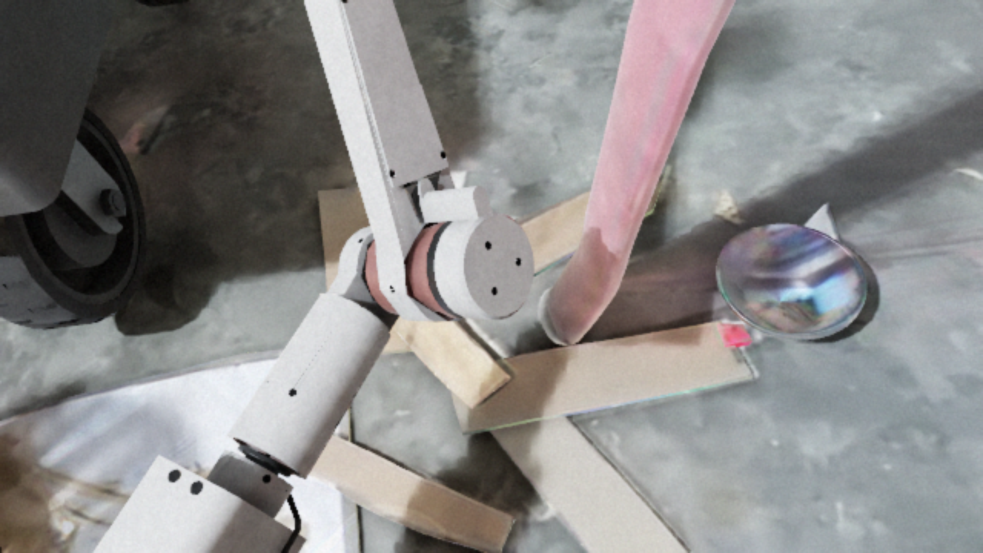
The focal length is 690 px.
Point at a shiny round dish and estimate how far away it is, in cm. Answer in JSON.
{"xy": [761, 277], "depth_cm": 51.5}
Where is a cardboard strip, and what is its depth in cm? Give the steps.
Position in the image: (546, 464)
Edge pixels: (559, 517), (614, 469)
Span in pixels = sqrt((614 - 559)**2 + (517 - 469)**2) = 73 px
Physical span ~ 4.7 cm
Distance = focal length * physical span / span in pixels = 690 * 4.7 / 73 = 44.4 cm
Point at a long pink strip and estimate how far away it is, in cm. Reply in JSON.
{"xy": [641, 114], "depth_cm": 28.0}
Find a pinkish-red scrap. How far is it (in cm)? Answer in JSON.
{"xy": [728, 334], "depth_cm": 49.0}
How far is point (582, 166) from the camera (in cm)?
59.4
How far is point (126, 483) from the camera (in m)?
0.484
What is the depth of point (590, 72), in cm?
65.2
